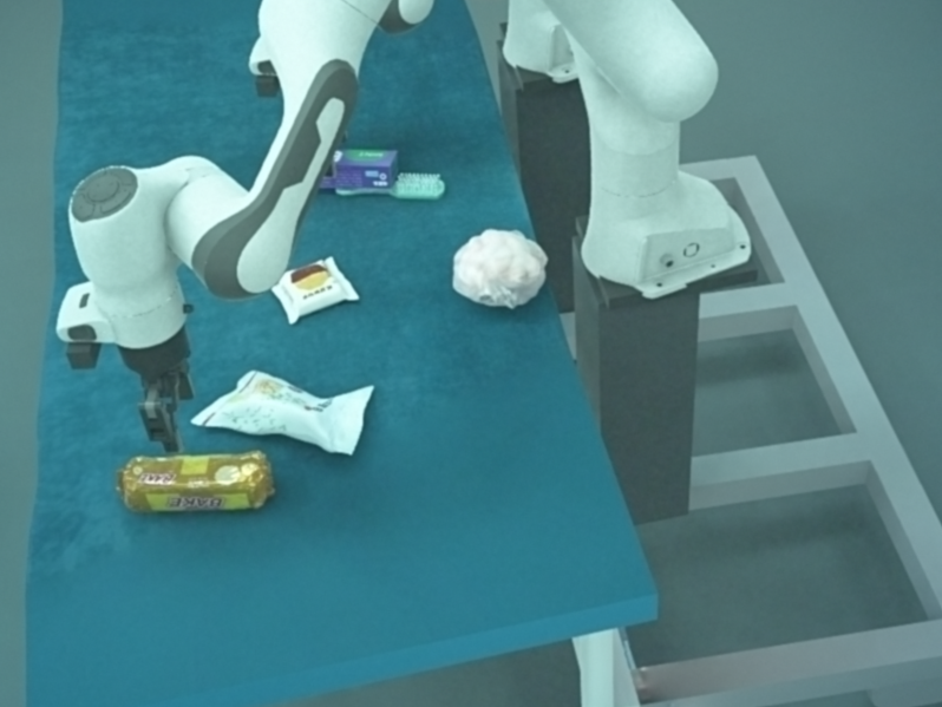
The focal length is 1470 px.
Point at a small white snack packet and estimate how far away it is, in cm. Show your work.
Location: (326, 282)
Edges: (280, 300), (344, 277)
Size in the image = sqrt((344 - 280)**2 + (300 - 277)**2) = 68 px
Physical size ~ 9.2 cm
Distance from the camera = focal length * physical size / size in the image = 1470 * 9.2 / 68 = 198.9 cm
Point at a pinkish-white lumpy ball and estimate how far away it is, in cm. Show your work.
Location: (510, 261)
Edges: (454, 262), (543, 272)
Size in the image = sqrt((543 - 454)**2 + (272 - 262)**2) = 90 px
Physical size ~ 11.7 cm
Distance from the camera = focal length * physical size / size in the image = 1470 * 11.7 / 90 = 191.1 cm
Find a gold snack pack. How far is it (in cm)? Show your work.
Location: (194, 490)
Edges: (116, 486), (271, 478)
Size in the image = sqrt((271 - 116)**2 + (486 - 478)**2) = 155 px
Physical size ~ 19.1 cm
Distance from the camera = focal length * physical size / size in the image = 1470 * 19.1 / 155 = 181.1 cm
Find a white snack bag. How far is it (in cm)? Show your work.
Location: (332, 430)
Edges: (216, 402), (362, 420)
Size in the image = sqrt((362 - 216)**2 + (420 - 402)**2) = 147 px
Physical size ~ 18.6 cm
Distance from the camera = focal length * physical size / size in the image = 1470 * 18.6 / 147 = 186.0 cm
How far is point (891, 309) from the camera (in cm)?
289.2
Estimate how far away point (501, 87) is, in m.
2.44
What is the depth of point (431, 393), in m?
1.85
